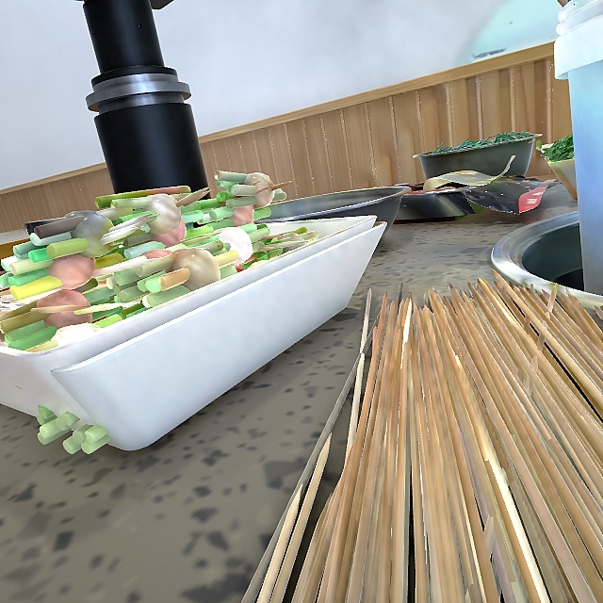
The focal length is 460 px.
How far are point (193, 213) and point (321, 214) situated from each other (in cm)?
20.2

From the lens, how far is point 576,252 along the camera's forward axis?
0.484 meters

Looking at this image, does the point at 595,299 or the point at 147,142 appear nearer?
the point at 595,299

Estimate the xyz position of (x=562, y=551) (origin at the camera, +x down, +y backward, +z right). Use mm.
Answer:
(51, -93, 53)

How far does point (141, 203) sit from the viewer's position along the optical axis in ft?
0.760

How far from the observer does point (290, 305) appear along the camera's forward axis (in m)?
0.247

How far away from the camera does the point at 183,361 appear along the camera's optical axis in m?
0.187

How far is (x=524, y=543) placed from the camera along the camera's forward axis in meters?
0.103

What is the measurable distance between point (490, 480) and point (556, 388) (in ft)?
0.204

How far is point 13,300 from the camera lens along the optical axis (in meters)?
0.390

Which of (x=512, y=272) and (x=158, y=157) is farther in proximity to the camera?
(x=158, y=157)

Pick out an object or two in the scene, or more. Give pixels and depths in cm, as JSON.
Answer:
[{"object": "skewer", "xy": [572, 473], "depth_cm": 12.3}, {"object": "white tray", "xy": [153, 382], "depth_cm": 17.6}, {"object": "skewered food", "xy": [70, 229], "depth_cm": 20.3}]

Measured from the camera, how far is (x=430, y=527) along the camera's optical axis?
0.113 metres

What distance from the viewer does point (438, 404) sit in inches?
6.53

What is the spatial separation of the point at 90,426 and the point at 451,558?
135 millimetres

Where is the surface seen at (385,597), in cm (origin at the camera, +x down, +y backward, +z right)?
(6.4, -9.9, 1.8)

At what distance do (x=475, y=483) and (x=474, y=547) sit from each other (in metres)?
0.026

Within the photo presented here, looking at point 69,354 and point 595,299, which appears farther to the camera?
point 595,299
